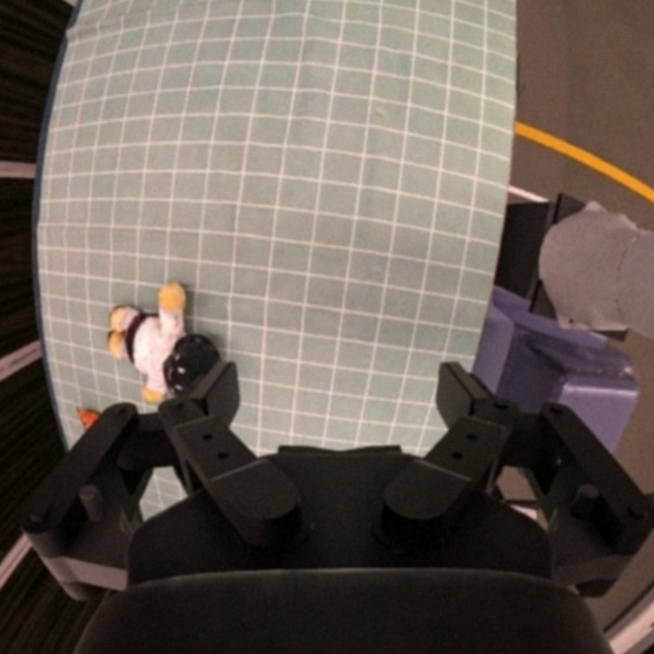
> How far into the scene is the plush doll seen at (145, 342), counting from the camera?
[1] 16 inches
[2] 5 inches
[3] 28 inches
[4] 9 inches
1
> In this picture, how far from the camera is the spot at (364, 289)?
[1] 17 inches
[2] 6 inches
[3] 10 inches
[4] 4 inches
1
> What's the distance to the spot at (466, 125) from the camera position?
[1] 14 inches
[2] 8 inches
1
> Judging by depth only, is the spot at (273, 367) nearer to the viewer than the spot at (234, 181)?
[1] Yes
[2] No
2
